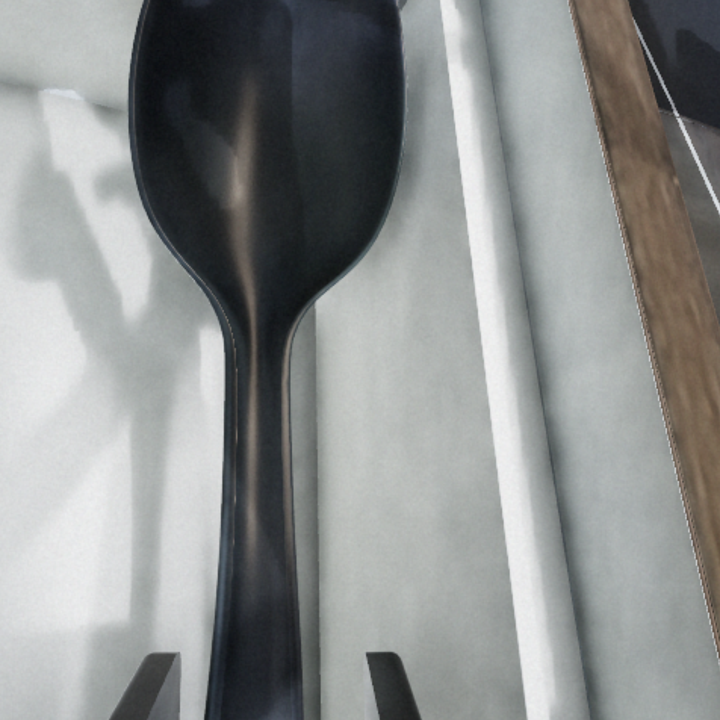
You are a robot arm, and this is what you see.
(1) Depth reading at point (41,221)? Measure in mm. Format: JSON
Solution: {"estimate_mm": 137}
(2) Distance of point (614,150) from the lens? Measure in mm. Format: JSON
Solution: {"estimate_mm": 89}
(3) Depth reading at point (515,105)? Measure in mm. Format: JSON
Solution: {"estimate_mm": 108}
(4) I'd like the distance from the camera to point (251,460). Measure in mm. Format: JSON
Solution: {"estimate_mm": 101}
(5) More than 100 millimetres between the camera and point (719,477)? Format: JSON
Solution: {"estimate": false}
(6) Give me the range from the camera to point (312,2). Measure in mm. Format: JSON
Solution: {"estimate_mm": 111}
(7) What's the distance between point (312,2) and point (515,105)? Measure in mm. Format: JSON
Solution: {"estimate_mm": 56}
